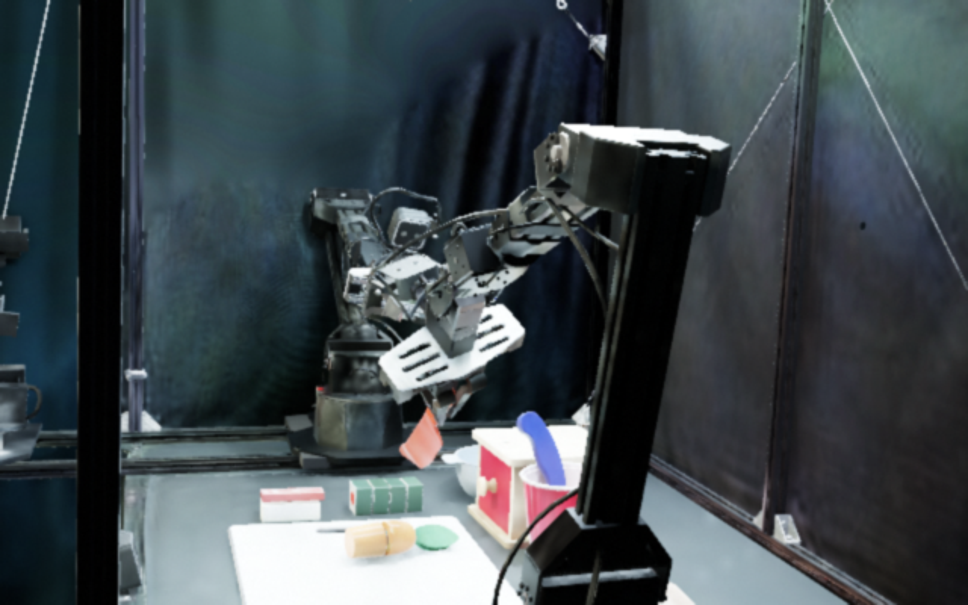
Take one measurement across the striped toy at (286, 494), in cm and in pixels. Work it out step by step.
True span: about 7.7 cm
Endpoints: (260, 495), (323, 493)
Span in the image = sqrt((323 - 260)^2 + (495 - 493)^2) = 63 px
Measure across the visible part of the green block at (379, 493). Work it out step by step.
True span: about 4.7 cm
Endpoints: (378, 478), (381, 514)
Span in the image = sqrt((381 - 378)^2 + (514 - 478)^2) = 36 px
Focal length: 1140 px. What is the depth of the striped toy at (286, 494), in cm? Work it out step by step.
Depth = focal length * true span / span in the image = 1140 * 7.7 / 63 = 139.3 cm
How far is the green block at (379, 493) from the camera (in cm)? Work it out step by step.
Depth = focal length * true span / span in the image = 1140 * 4.7 / 36 = 148.8 cm
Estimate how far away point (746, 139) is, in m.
1.474
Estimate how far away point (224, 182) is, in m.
1.736
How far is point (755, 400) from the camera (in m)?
1.448
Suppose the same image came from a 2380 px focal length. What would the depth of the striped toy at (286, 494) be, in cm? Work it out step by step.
Depth = focal length * true span / span in the image = 2380 * 7.7 / 63 = 290.9 cm
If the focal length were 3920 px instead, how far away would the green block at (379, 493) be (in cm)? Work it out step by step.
Depth = focal length * true span / span in the image = 3920 * 4.7 / 36 = 511.8 cm
